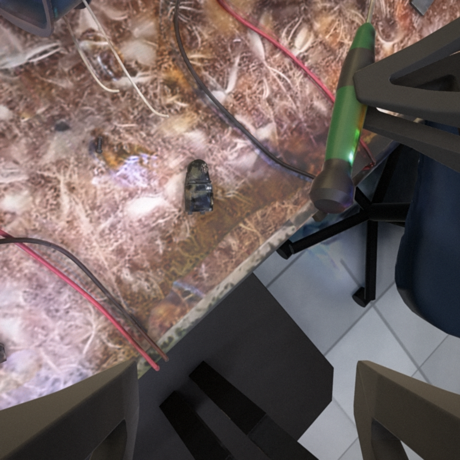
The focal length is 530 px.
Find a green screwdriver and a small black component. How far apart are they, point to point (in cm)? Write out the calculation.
Green screwdriver: at (342, 146), depth: about 22.9 cm
Small black component: at (197, 200), depth: about 40.6 cm
Offset across the image: about 7.5 cm
Depth offset = 40.6 - 22.9 = 17.7 cm
Total distance = sqrt(offset across the image^2 + depth offset^2) = sqrt(7.5^2 + 17.7^2) = 19.2 cm
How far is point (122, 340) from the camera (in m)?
0.405
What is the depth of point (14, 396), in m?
0.378
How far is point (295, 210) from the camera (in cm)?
45.6
